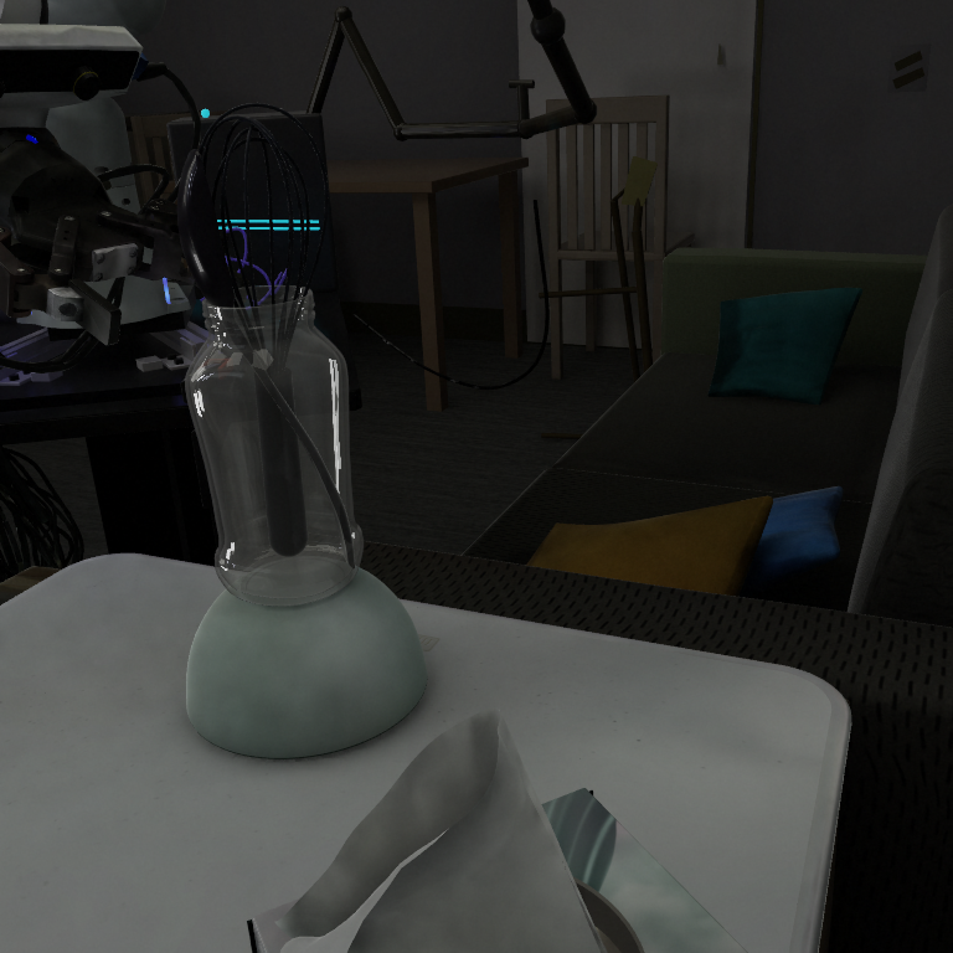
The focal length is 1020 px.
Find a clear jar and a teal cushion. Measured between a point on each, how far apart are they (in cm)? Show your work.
Clear jar: pixel (298, 478), depth ≈ 54.9 cm
Teal cushion: pixel (761, 357), depth ≈ 186.8 cm
Difference in the image plane ≈ 65.8 cm
Depth difference = 186.8 - 54.9 = 131.9 cm
Straight-line distance = sqrt(difference in the image plane^2 + depth difference^2) = sqrt(65.8^2 + 131.9^2) = 147.4 cm
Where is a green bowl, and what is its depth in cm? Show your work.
Location: (341, 642)
Opposite edges: (186, 687), (421, 647)
Apparent span = sqrt((421 - 186)^2 + (687 - 647)^2) = 238 px
Actual span ≈ 14.0 cm
Distance from the camera = focal length * actual span / apparent span = 1020 * 14.0 / 238 = 60.0 cm
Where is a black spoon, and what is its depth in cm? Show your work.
Location: (195, 187)
Opposite edges: (183, 165), (216, 306)
Apparent span = sqrt((216 - 183)^2 + (306 - 165)^2) = 145 px
Actual span ≈ 7.2 cm
Distance from the camera = focal length * actual span / apparent span = 1020 * 7.2 / 145 = 50.6 cm
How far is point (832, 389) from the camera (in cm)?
190.7
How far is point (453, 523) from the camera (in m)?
2.519
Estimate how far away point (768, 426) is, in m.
1.732
